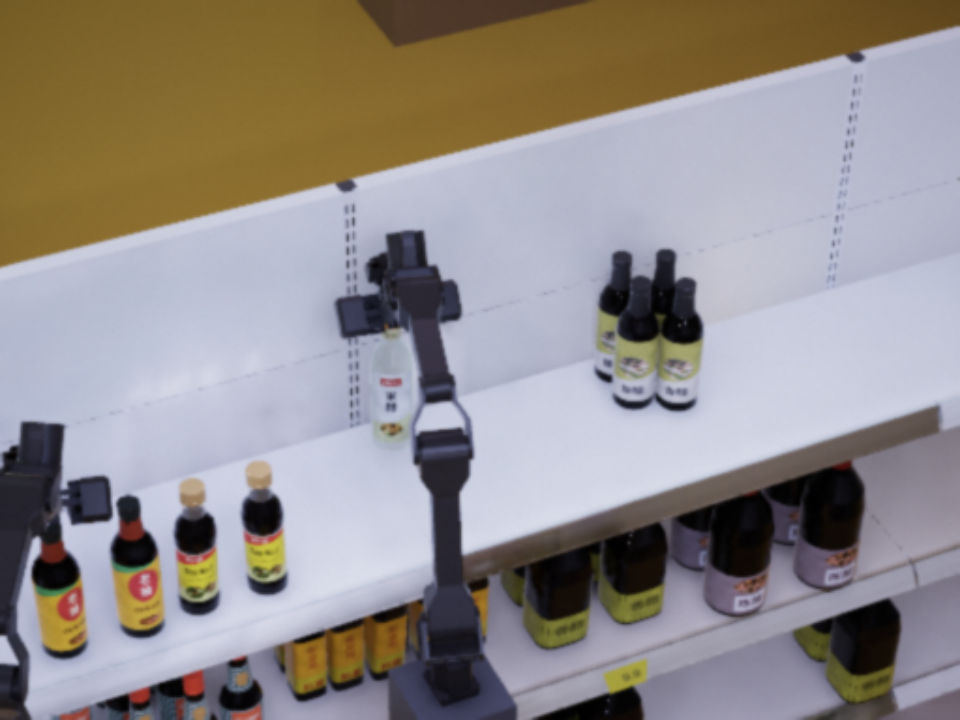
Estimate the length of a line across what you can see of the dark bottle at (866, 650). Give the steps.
Physical size ≈ 11.9 cm
Edge pixels: (829, 644), (895, 655)
Size in the image = sqrt((895 - 829)^2 + (655 - 644)^2) = 67 px
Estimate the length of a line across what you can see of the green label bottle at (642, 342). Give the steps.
Physical size ≈ 6.8 cm
Edge pixels: (615, 341), (657, 344)
Size in the image = sqrt((657 - 615)^2 + (344 - 341)^2) = 42 px
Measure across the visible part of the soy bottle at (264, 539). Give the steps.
Physical size ≈ 6.0 cm
Edge pixels: (244, 542), (284, 538)
Size in the image = sqrt((284 - 244)^2 + (542 - 538)^2) = 40 px
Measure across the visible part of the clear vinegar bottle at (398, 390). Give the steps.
Physical size ≈ 6.7 cm
Edge pixels: (371, 390), (414, 390)
Size in the image = 414 - 371 = 43 px
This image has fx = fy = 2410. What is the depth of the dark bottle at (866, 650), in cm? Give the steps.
Distance = focal length * physical size / size in the image = 2410 * 11.9 / 67 = 428.0 cm
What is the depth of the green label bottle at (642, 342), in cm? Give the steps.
Distance = focal length * physical size / size in the image = 2410 * 6.8 / 42 = 390.2 cm
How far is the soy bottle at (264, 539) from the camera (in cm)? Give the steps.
Distance = focal length * physical size / size in the image = 2410 * 6.0 / 40 = 361.5 cm
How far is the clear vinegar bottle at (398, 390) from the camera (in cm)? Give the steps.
Distance = focal length * physical size / size in the image = 2410 * 6.7 / 43 = 375.5 cm
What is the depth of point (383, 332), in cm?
361.2
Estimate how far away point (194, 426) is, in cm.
375.0
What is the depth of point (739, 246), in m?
4.041
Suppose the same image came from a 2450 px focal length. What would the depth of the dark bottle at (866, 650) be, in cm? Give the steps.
Distance = focal length * physical size / size in the image = 2450 * 11.9 / 67 = 435.1 cm
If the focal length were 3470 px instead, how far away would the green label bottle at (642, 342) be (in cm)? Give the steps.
Distance = focal length * physical size / size in the image = 3470 * 6.8 / 42 = 561.8 cm
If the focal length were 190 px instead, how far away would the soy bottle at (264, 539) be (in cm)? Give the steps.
Distance = focal length * physical size / size in the image = 190 * 6.0 / 40 = 28.5 cm
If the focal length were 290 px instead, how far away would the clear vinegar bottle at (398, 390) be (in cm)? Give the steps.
Distance = focal length * physical size / size in the image = 290 * 6.7 / 43 = 45.2 cm
